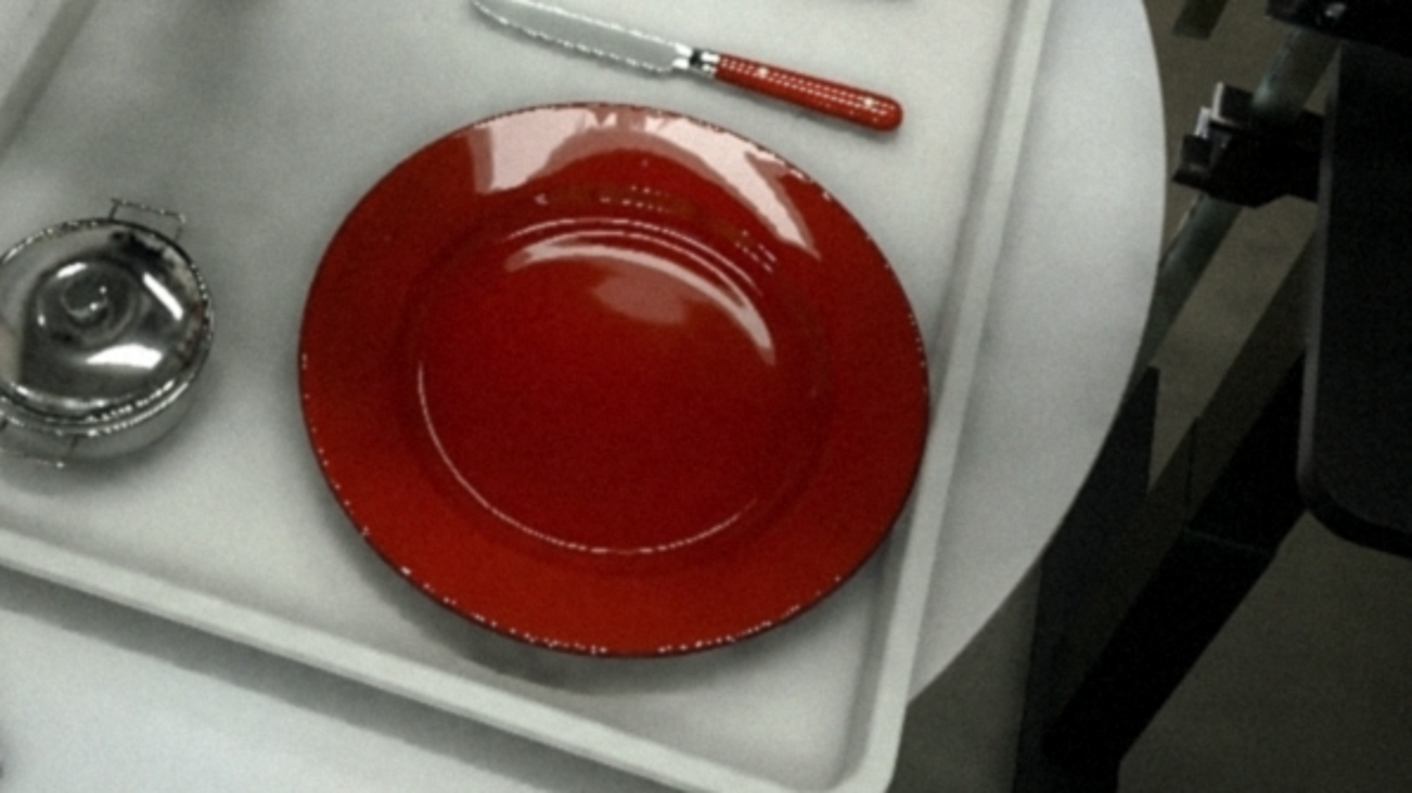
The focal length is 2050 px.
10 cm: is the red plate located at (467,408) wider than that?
Yes
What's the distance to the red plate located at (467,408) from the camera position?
Around 84.0 cm.
